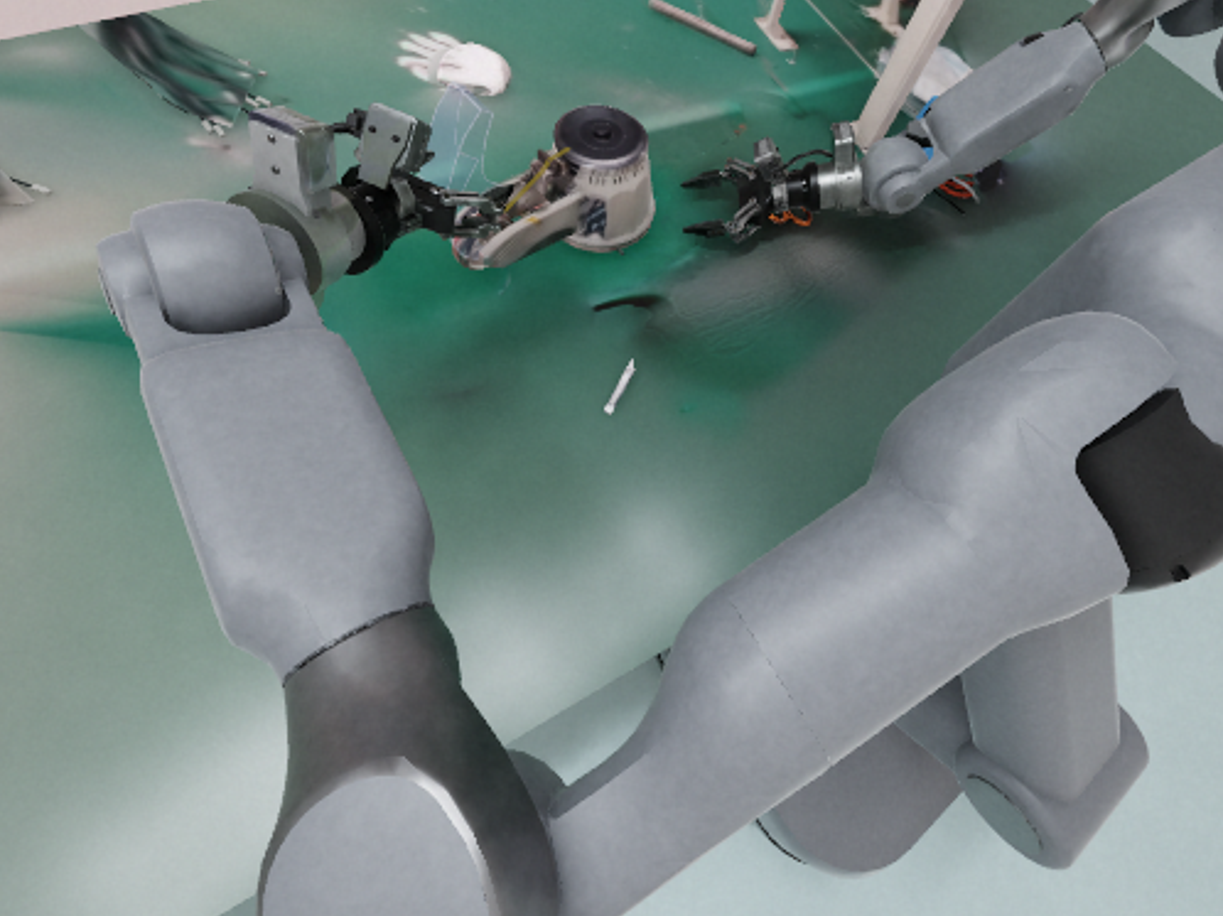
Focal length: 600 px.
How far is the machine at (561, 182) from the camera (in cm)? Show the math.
True size ~ 15.2 cm
Opposite edges: (555, 122), (568, 242)
Apparent size = sqrt((568 - 555)**2 + (242 - 122)**2) = 121 px
Distance from the camera = focal length * true size / apparent size = 600 * 15.2 / 121 = 75.4 cm
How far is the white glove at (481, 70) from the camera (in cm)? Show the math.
True size ~ 11.5 cm
Opposite edges: (442, 58), (510, 80)
Apparent size = sqrt((510 - 442)**2 + (80 - 58)**2) = 71 px
Distance from the camera = focal length * true size / apparent size = 600 * 11.5 / 71 = 97.2 cm
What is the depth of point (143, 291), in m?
0.329
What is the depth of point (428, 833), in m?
0.213
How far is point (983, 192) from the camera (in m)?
1.053
